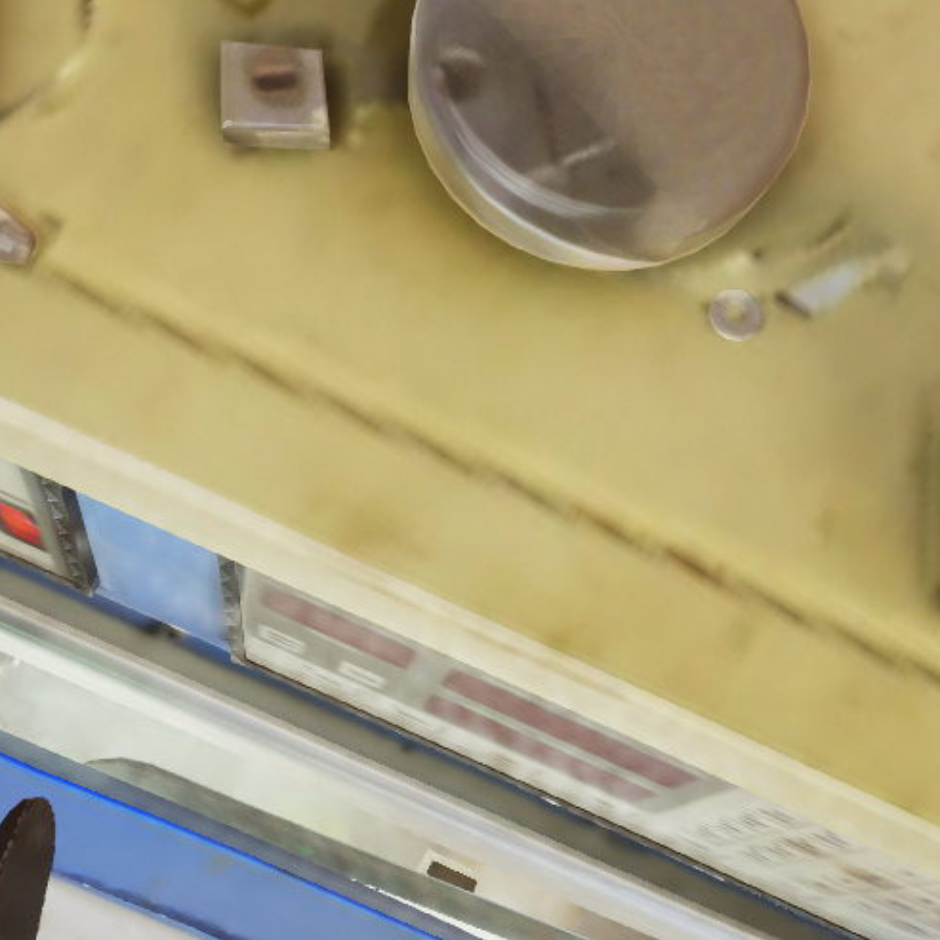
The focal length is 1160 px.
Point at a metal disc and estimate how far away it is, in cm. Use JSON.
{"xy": [624, 33], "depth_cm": 20.0}
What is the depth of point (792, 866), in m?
0.30
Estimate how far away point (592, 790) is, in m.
0.31
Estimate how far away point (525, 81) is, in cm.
19.6
